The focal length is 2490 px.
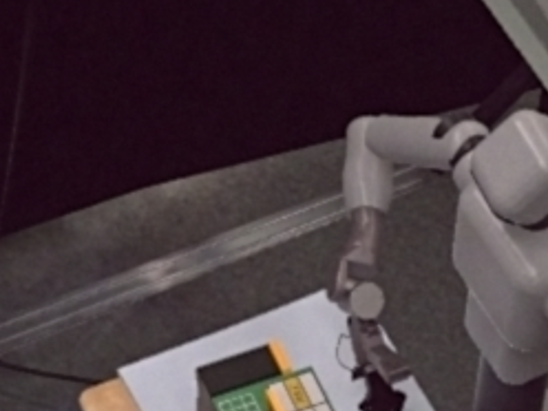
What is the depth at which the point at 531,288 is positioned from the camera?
13.681 ft

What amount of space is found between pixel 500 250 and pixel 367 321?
392mm

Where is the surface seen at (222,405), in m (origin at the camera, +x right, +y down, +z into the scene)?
(-0.090, 0.348, 4.324)

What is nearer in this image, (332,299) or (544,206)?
(544,206)

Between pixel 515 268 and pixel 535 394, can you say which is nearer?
pixel 515 268

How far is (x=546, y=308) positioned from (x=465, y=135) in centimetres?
36.6

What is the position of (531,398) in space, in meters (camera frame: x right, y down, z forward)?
(0.473, 0.355, 4.572)

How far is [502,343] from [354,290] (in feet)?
0.948

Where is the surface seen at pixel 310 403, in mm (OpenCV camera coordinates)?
(64, 344, 4330)

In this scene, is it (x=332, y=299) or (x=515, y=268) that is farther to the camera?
(x=332, y=299)

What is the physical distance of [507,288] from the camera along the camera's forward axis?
4.219 m

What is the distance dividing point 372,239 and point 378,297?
0.115 m

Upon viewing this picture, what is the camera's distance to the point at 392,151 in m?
4.549

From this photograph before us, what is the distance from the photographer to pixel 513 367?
173.91 inches

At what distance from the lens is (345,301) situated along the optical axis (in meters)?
4.498

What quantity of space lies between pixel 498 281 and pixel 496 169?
0.823 ft

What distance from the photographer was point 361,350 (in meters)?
4.523

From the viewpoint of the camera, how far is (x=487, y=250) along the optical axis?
167.01 inches

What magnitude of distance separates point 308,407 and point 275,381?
0.262 feet

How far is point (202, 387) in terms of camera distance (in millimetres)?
4385

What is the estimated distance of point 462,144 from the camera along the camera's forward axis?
4369mm
